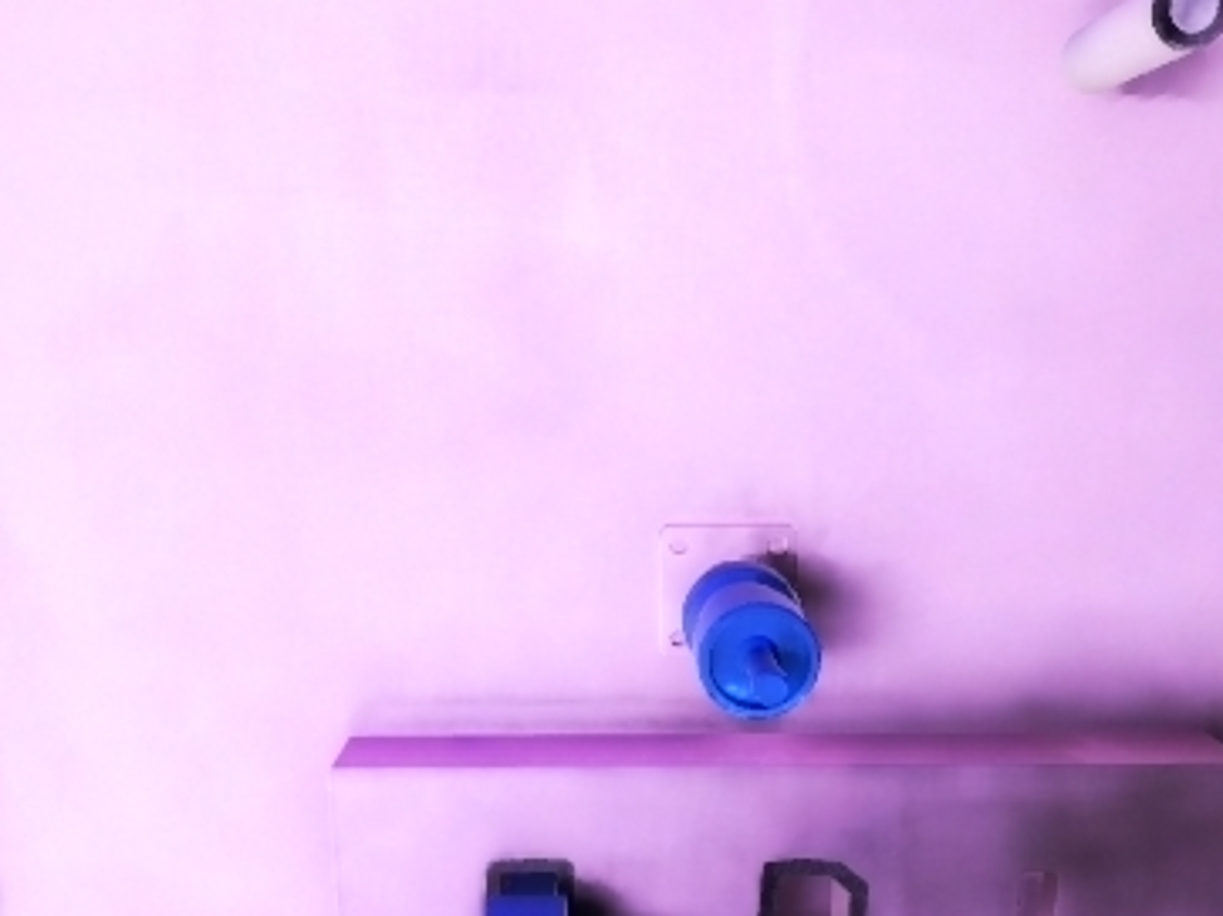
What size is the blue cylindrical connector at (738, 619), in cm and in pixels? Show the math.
Physical span: about 1.8 cm
Edges: (713, 568), (785, 712)
Apparent span = sqrt((785 - 713)^2 + (712 - 568)^2) = 161 px
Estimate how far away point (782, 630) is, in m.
0.10
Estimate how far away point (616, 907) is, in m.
0.12
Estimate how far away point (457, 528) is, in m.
0.12
